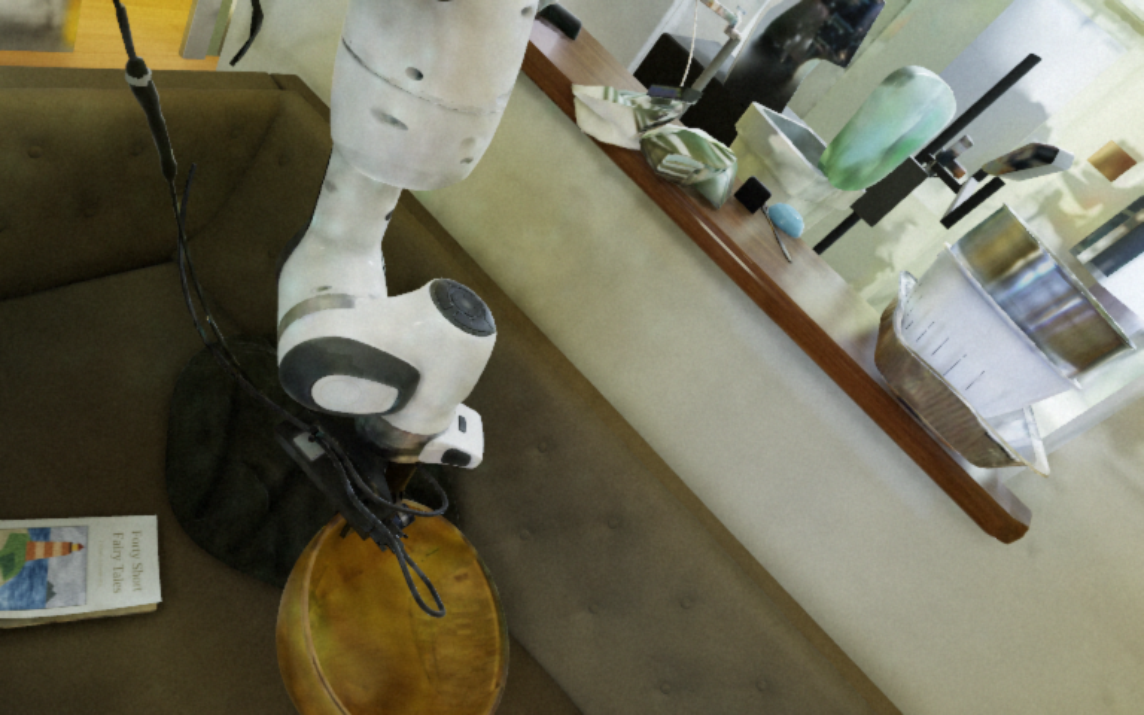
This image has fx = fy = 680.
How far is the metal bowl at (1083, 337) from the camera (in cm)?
81.7
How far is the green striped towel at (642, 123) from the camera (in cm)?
95.7
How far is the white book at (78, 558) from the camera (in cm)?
82.1
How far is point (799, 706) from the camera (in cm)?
100.1
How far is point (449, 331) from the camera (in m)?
0.568
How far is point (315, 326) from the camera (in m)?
0.544
